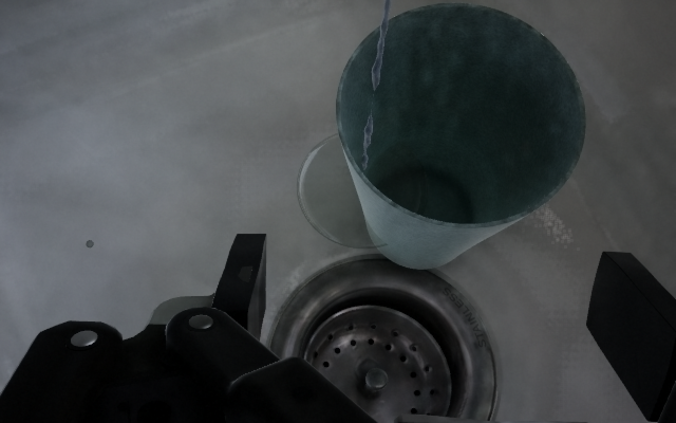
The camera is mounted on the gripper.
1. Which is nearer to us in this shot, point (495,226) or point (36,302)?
point (495,226)
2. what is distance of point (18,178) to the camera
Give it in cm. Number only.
34.9
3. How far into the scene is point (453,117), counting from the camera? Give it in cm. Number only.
31.1
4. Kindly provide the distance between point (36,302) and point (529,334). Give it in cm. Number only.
24.6
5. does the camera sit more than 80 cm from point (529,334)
no
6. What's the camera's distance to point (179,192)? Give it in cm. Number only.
35.1
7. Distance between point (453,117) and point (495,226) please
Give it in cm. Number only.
10.1
